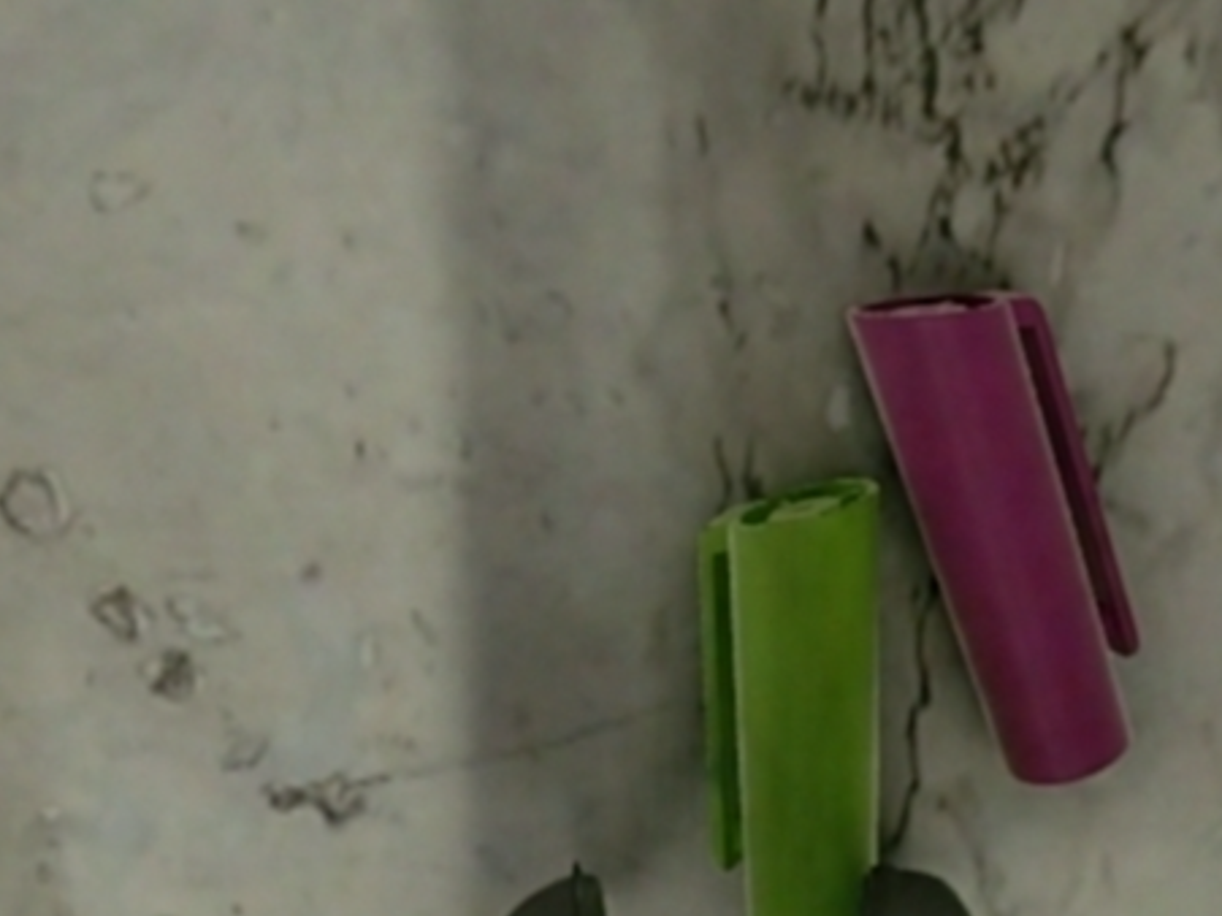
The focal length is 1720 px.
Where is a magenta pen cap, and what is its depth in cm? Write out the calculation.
Pixel: (1017, 456)
Edges: (939, 295), (1102, 769)
Size in pixels = sqrt((1102 - 939)^2 + (769 - 295)^2) = 501 px
Real size ≈ 4.1 cm
Depth = focal length * real size / size in pixels = 1720 * 4.1 / 501 = 14.1 cm
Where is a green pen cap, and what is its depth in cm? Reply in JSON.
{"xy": [808, 543], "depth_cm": 13.2}
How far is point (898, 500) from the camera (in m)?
0.144
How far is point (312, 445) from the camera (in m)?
0.144
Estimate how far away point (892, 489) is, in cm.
14.4
